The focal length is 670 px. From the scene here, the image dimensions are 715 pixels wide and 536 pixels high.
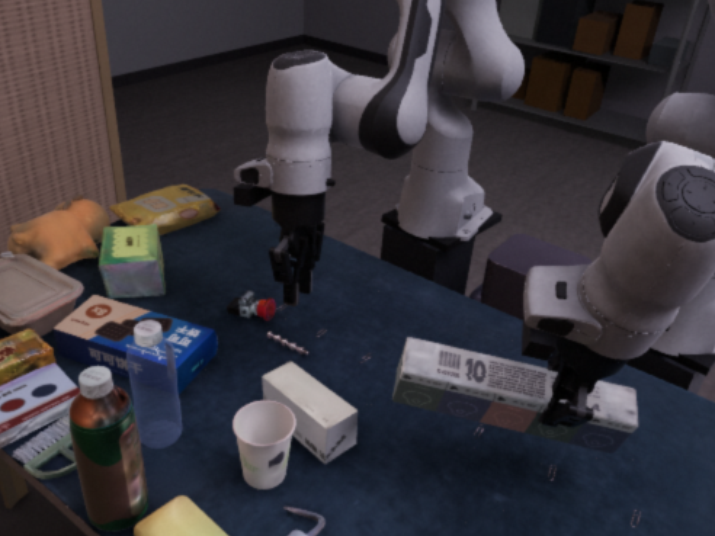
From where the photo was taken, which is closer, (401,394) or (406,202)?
(401,394)

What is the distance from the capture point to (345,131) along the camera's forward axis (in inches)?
35.38

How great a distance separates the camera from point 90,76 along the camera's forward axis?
60.11 inches

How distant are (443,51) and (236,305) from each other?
1.881 ft

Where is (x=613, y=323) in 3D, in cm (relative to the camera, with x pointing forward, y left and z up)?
(60.2, -22.9, -4.9)

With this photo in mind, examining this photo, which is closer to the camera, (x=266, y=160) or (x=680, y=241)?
(x=680, y=241)

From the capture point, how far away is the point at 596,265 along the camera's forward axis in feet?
2.02

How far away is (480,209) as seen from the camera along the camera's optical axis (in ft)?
4.71

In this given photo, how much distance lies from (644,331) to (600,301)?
4.6 centimetres

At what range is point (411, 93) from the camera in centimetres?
85.6

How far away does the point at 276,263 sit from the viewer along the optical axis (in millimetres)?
917

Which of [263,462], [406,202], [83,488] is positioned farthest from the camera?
[406,202]

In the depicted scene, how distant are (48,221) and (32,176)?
1.304 ft

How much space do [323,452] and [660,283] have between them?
0.46 metres

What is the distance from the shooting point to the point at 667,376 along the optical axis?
1087mm

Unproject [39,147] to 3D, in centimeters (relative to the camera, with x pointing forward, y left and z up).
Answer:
(146.5, 70.1, 26.7)

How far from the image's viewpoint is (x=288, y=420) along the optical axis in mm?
809
